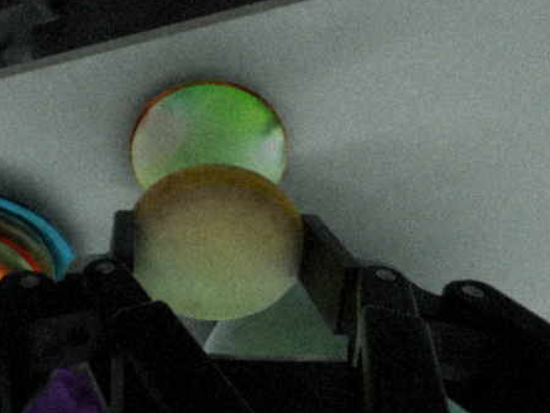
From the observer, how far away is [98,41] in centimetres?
87.3

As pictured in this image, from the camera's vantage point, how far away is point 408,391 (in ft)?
0.308

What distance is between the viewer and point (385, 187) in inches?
9.97

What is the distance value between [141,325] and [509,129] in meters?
0.214

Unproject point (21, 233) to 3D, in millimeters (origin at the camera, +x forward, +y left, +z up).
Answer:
(193, 115, -13)

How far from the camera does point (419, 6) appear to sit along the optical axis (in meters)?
0.206

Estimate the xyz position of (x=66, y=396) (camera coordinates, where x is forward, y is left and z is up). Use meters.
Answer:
(0.246, 0.112, -0.098)

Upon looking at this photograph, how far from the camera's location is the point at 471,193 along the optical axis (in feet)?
0.880

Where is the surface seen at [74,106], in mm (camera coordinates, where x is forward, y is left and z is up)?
(186, 89, 44)

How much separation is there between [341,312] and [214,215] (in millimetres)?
44

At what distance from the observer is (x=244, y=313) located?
0.585 feet

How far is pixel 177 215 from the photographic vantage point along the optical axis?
0.486 ft

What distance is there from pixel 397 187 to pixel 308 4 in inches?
4.10

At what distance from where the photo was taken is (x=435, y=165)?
0.253m

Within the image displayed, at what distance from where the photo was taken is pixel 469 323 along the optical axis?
0.133m
